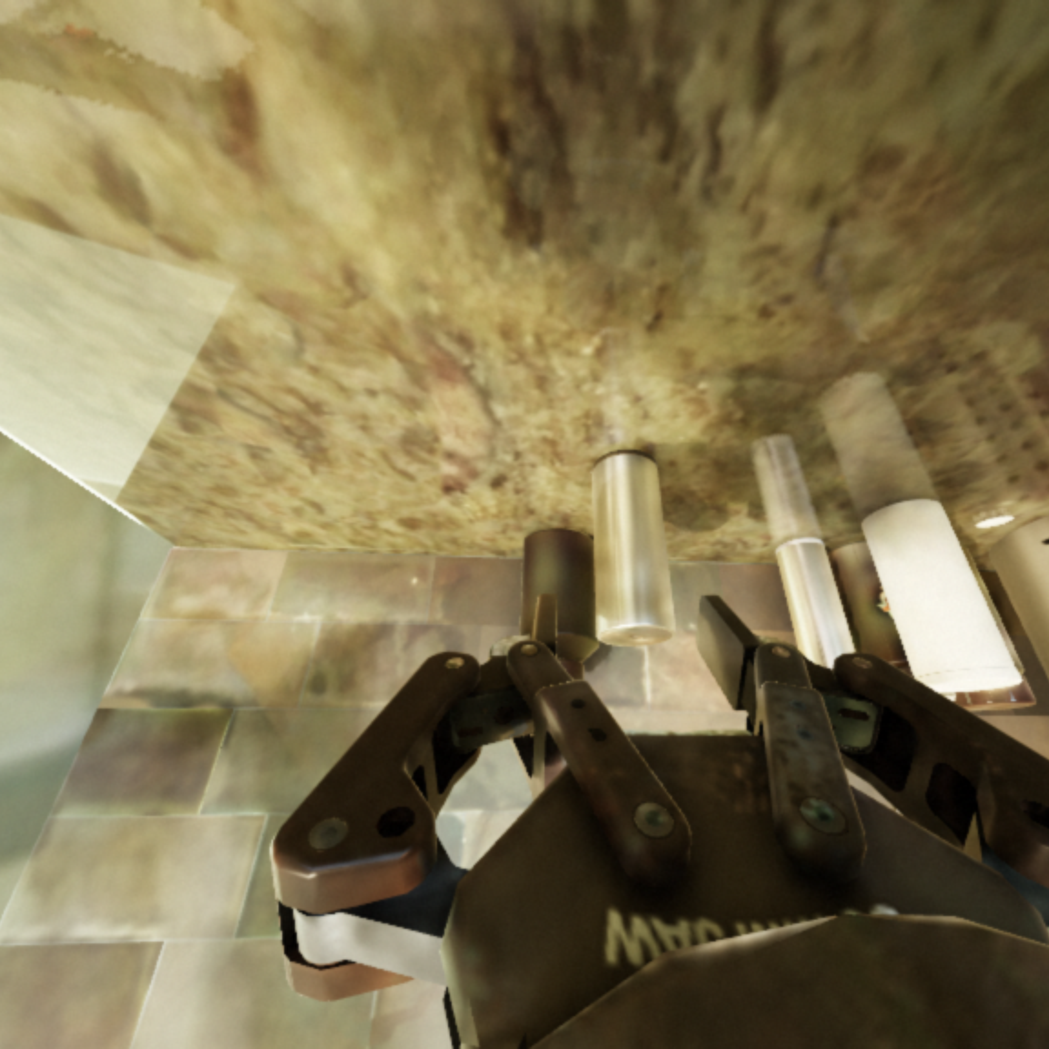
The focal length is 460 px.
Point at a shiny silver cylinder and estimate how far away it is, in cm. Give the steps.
Location: (634, 558)
Edge pixels: (630, 449), (636, 646)
Apparent span = sqrt((636 - 630)^2 + (646 - 449)^2) = 197 px
Real span: about 8.3 cm
Distance = focal length * real span / apparent span = 460 * 8.3 / 197 = 19.4 cm
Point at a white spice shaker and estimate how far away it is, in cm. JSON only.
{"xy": [931, 565], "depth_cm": 22.3}
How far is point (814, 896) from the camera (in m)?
0.063
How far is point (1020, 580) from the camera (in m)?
0.267
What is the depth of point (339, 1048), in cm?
19.2
